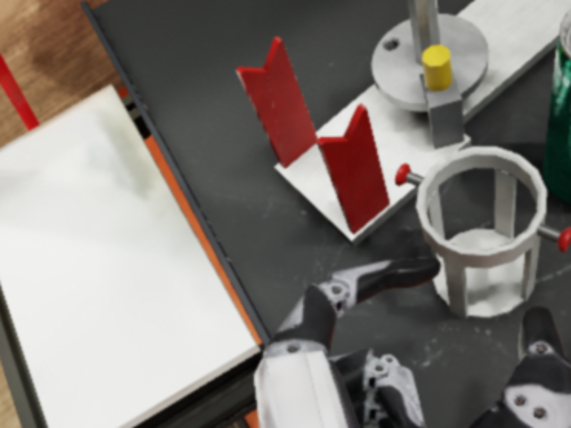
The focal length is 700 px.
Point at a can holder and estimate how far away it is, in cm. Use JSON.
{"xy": [471, 280], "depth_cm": 43.1}
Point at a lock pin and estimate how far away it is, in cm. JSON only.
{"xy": [439, 77], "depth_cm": 42.2}
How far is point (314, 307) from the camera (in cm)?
25.1
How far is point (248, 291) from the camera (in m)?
0.474
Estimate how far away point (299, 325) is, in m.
0.246
